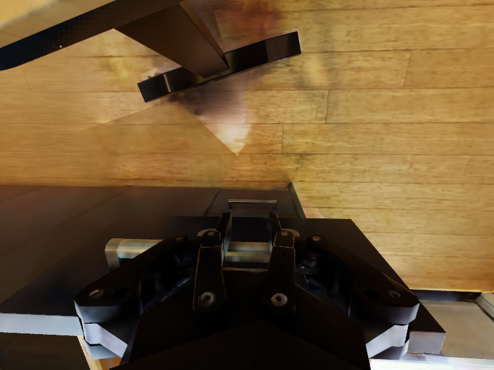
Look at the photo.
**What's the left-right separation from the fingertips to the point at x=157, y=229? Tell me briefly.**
From here, 112 millimeters to the left.

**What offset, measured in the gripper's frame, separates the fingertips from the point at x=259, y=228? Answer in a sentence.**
Travel 12 millimeters to the right, 42 millimeters down and 68 millimeters forward.

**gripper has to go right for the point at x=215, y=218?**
no

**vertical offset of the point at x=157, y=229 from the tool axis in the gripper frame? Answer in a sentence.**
The point at x=157, y=229 is 43 millimeters down.

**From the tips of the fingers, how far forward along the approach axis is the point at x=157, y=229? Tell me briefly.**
About 67 millimeters.

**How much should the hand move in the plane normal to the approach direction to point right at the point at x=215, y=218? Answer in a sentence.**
The in-plane displacement from the gripper axis to the point at x=215, y=218 amounts to 46 millimeters to the left and 41 millimeters down.

